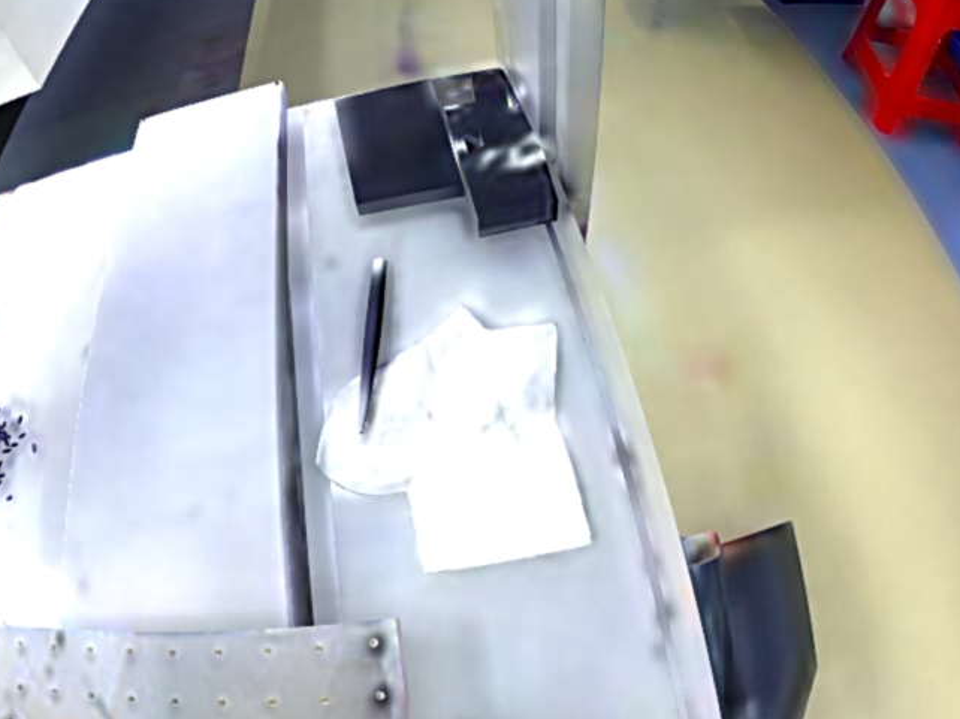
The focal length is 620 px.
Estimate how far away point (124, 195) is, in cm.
37.8
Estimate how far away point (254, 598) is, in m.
0.220
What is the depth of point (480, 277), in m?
0.317
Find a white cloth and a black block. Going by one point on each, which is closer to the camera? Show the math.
White cloth: pixel (495, 483), depth: about 25.3 cm
Black block: pixel (477, 135), depth: about 35.4 cm
Compare the depths: 25.3 < 35.4
Closer: white cloth
